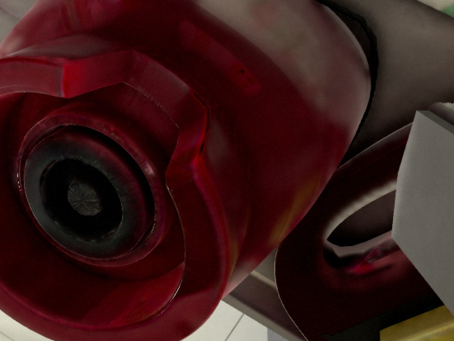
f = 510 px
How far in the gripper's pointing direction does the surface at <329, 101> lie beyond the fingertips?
11.4 centimetres.
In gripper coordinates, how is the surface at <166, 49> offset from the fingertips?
Right: 0.1 centimetres, up: 0.4 centimetres and forward: 9.5 centimetres.
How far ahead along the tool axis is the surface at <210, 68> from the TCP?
9.2 centimetres.
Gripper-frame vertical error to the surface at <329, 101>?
Down: 2.0 centimetres.
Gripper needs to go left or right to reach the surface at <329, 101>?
Right.
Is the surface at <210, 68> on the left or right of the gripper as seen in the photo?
Right.
